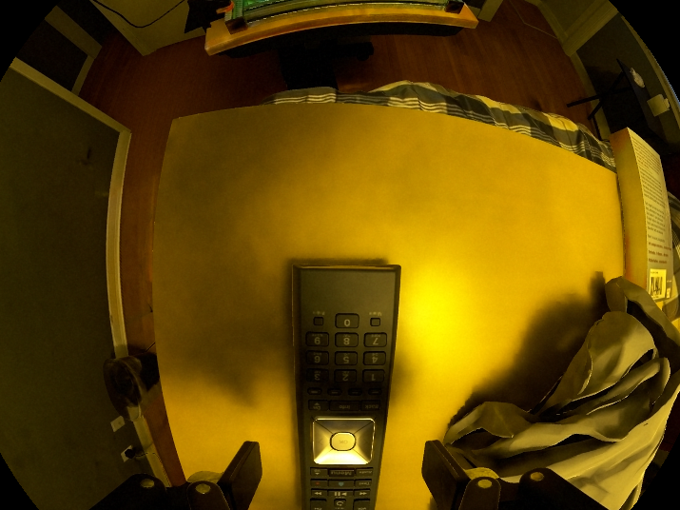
How far must the jaws travel forward to reach the level of the paperback book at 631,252?
1.2 centimeters
What would it take, sideways and vertically, for the arm to point at the paperback book?
[A] left 27.6 centimeters; down 10.6 centimeters
[B] right 27.6 centimeters; down 10.6 centimeters
[C] left 27.6 centimeters; up 10.6 centimeters
[D] right 27.6 centimeters; up 10.6 centimeters
D
The distance from the gripper fingertips to the point at 225,304 is what?
[A] 10.3 centimeters
[B] 5.6 centimeters
A
